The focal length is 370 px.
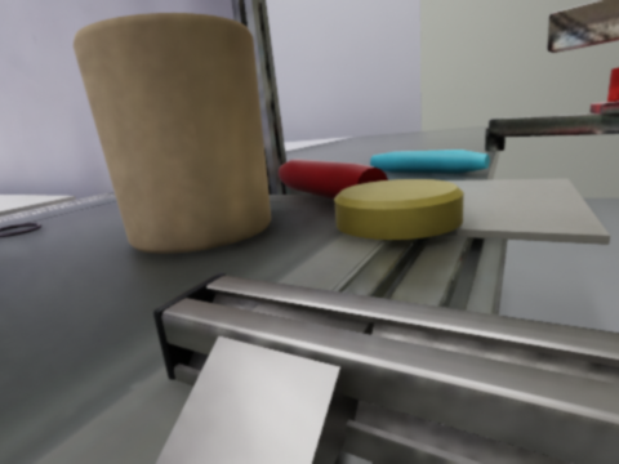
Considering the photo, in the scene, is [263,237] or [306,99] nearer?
[263,237]

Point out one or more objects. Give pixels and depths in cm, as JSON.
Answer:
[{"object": "yellow disc", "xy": [370, 203], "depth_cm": 22.1}, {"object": "blue cylinder", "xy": [409, 159], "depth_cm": 46.7}]

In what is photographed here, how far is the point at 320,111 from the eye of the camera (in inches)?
69.43

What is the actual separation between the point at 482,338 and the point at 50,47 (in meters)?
0.750

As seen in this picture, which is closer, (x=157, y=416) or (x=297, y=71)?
(x=157, y=416)

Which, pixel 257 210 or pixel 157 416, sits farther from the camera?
pixel 257 210

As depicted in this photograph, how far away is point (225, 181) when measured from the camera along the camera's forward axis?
221 millimetres

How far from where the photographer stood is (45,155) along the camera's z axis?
0.683m

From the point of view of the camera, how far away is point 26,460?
88mm

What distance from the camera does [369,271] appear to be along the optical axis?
0.621ft

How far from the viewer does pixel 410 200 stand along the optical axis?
0.702 ft

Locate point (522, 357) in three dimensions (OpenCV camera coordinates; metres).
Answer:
(0.047, 0.028, 0.083)

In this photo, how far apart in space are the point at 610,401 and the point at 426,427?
3.6cm

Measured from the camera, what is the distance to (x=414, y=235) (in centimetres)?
21.6

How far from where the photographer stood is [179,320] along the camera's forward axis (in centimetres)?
10.3

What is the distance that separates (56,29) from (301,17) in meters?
1.343

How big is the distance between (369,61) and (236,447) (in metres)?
1.732

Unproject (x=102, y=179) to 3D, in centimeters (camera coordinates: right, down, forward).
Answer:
(-35.6, -9.0, 61.9)
